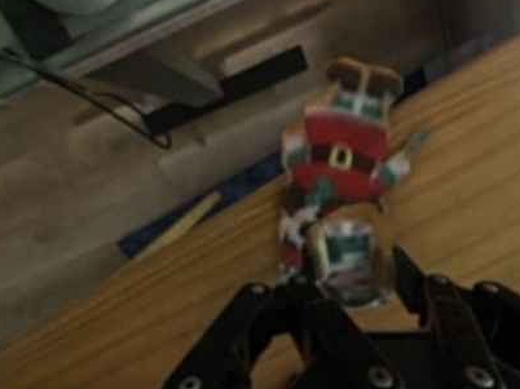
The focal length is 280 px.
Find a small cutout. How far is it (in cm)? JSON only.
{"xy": [358, 288], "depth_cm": 17.3}
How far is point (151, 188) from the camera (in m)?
1.135
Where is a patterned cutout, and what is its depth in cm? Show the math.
Pixel: (347, 166)
Edges: (280, 142), (384, 197)
Span in the image = √((384 - 280)² + (197 - 142)²) = 118 px
Actual span ≈ 8.0 cm
Depth = focal length × actual span / span in the image = 280 × 8.0 / 118 = 19.0 cm
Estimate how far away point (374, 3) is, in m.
0.969
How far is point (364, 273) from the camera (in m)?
0.169
